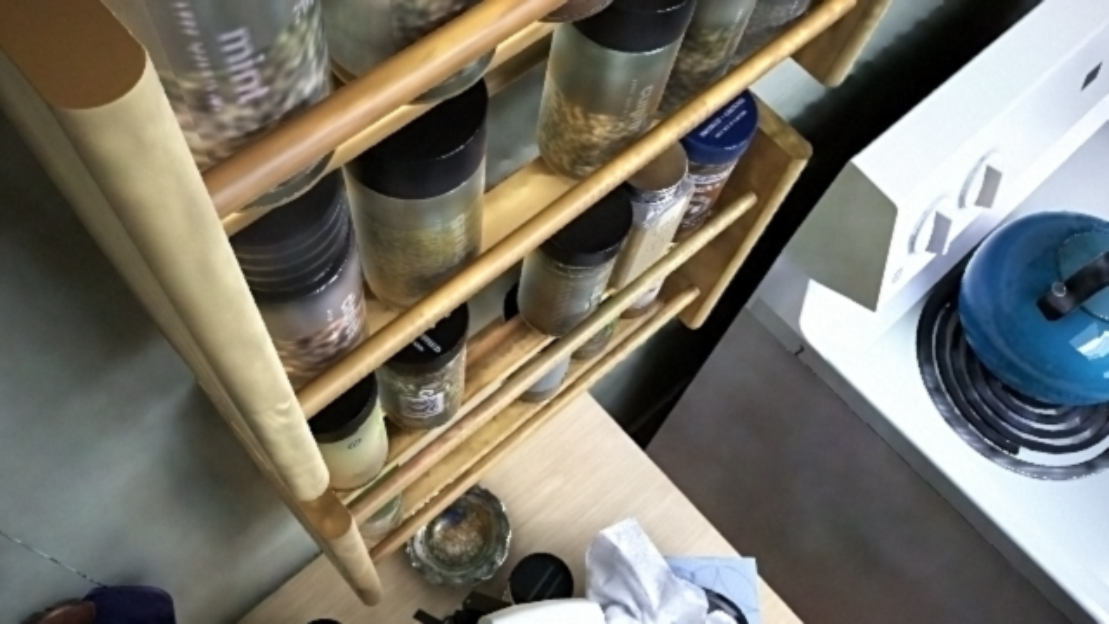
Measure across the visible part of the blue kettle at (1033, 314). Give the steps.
Physical size ≈ 18.2 cm
Endpoints: (1033, 213), (1033, 398)
Size in the image = 398 − 213 = 185 px
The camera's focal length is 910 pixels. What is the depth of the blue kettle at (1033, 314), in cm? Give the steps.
Depth = focal length × physical size / size in the image = 910 × 18.2 / 185 = 89.5 cm
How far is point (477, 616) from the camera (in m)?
0.575
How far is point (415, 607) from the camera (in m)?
0.777
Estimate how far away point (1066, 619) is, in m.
0.866
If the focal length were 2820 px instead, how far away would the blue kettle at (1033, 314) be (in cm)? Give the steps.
Depth = focal length × physical size / size in the image = 2820 × 18.2 / 185 = 277.4 cm
